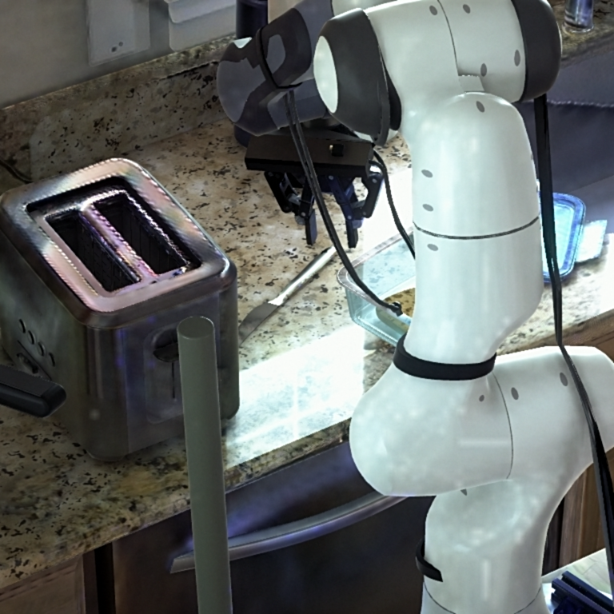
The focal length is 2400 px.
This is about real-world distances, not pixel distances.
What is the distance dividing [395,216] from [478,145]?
0.546 m

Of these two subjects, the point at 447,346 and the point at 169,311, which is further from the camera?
the point at 169,311

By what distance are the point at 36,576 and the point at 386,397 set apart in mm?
573

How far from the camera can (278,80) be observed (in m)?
2.327

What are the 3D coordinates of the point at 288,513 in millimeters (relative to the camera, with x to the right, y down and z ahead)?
(-21, 229, 2659)

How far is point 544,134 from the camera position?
2.122 metres

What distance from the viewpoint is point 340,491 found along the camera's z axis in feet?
8.827

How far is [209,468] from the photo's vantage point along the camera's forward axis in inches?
73.92

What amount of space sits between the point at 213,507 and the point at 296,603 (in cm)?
86.9

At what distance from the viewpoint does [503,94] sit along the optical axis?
6.832 ft

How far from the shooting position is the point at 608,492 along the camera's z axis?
6.880 feet

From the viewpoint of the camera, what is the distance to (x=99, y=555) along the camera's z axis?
101.24 inches

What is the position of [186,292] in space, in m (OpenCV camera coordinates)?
(-0.124, -0.015, 2.476)

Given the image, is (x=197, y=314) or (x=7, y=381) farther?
(x=197, y=314)

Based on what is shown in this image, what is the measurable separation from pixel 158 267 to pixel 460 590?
598 mm

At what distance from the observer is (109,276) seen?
102.32 inches

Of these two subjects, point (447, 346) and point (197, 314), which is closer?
point (447, 346)
